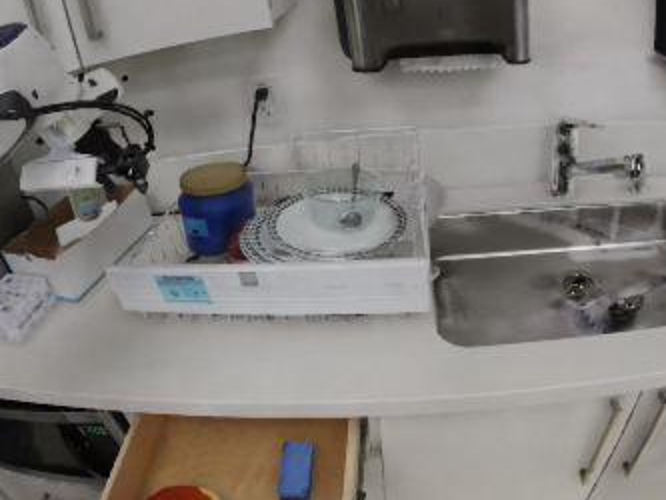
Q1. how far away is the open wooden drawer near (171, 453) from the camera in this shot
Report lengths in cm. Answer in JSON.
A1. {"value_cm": 84.1}

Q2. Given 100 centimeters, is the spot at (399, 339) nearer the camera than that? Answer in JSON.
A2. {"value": true}

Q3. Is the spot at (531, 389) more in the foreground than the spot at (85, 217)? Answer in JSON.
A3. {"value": true}

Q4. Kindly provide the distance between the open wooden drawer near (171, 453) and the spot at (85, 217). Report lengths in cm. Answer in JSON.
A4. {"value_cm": 60.1}

